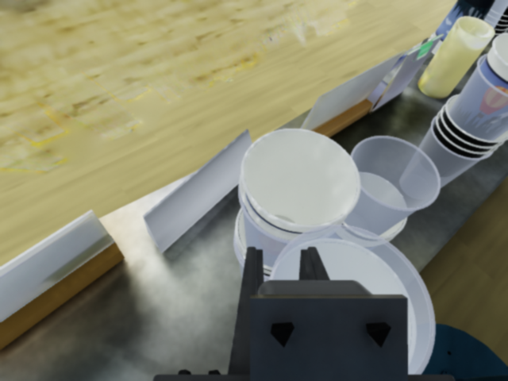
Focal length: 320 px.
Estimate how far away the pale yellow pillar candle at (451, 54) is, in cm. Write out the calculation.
Real size ≈ 7.1 cm
Edge pixels: (440, 46), (469, 68)
Size in pixels = √((469 - 440)² + (68 - 46)²) = 36 px
Distance from the camera = focal length · real size / size in pixels = 320 · 7.1 / 36 = 63.1 cm
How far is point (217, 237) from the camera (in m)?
0.495
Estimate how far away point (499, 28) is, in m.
0.841
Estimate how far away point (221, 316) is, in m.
0.435
